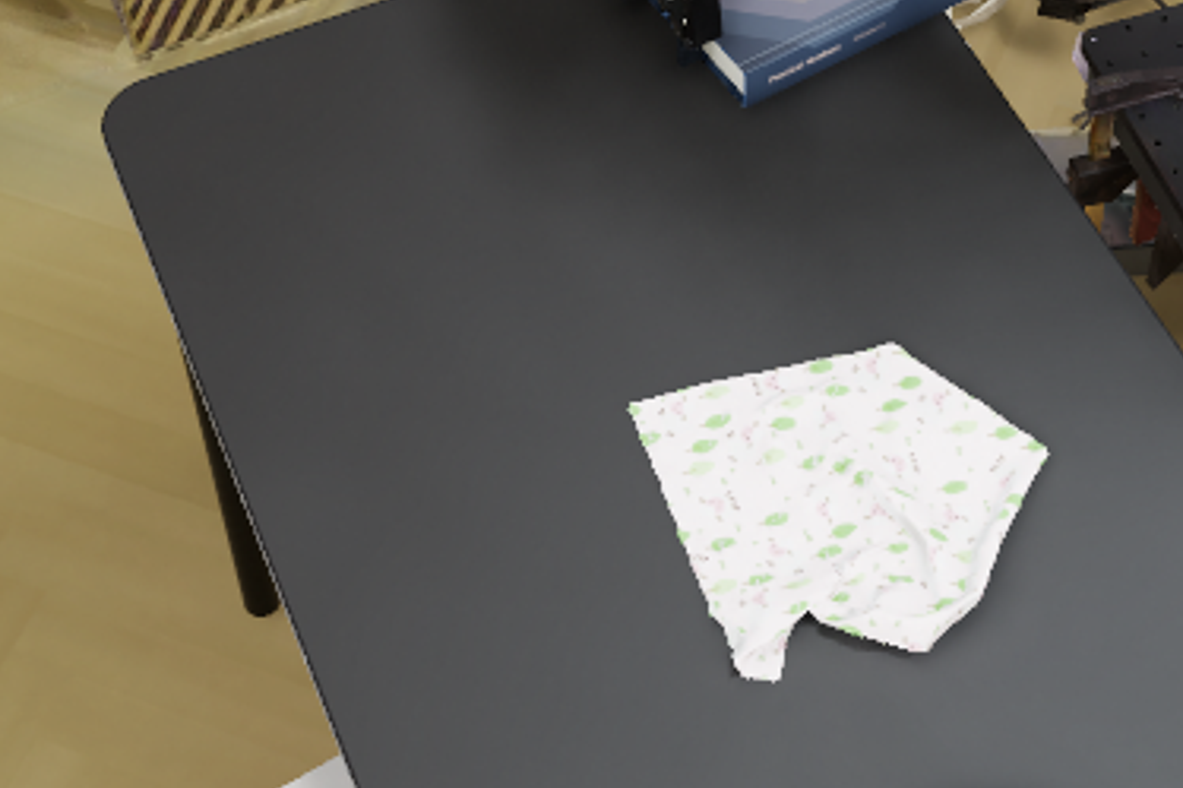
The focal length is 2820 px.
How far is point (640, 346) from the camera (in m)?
2.164
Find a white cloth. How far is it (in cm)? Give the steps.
Position in the image: (922, 511)
Edge pixels: (686, 544), (1037, 469)
Apparent size = sqrt((1037 - 686)**2 + (544 - 469)**2) = 359 px
Physical size ~ 25.8 cm
Depth = focal length * physical size / apparent size = 2820 * 25.8 / 359 = 202.7 cm
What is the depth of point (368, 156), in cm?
232.3
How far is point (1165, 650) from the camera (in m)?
1.941
